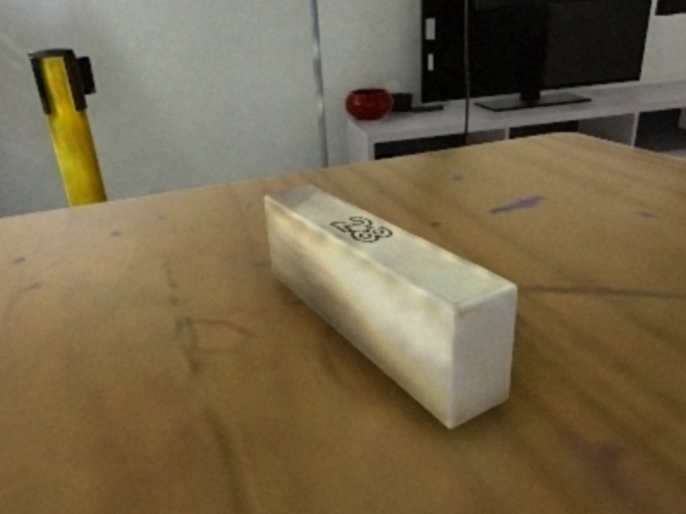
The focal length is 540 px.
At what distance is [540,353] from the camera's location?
11.6cm

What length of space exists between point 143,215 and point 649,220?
0.181 m

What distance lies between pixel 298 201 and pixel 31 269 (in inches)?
3.75

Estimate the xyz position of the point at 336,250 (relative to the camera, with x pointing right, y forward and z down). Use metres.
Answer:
(-0.002, 0.115, -0.002)

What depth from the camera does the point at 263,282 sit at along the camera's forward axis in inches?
5.99

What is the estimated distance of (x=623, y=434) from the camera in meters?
0.095

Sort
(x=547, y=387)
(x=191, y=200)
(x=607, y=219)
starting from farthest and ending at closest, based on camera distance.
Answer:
1. (x=191, y=200)
2. (x=607, y=219)
3. (x=547, y=387)

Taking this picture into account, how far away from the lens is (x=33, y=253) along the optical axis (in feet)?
0.592

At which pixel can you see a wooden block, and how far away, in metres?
(365, 289), 0.109 metres

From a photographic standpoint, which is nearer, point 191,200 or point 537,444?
point 537,444

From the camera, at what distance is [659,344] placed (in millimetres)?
117

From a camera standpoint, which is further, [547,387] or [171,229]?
[171,229]

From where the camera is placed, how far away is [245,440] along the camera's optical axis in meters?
0.097

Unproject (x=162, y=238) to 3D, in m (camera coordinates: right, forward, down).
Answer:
(-0.064, 0.187, -0.007)

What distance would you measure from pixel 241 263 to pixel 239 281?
1.2 centimetres

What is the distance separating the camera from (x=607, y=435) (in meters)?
0.094

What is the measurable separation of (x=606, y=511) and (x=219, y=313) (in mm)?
93

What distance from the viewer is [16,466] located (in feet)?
0.308
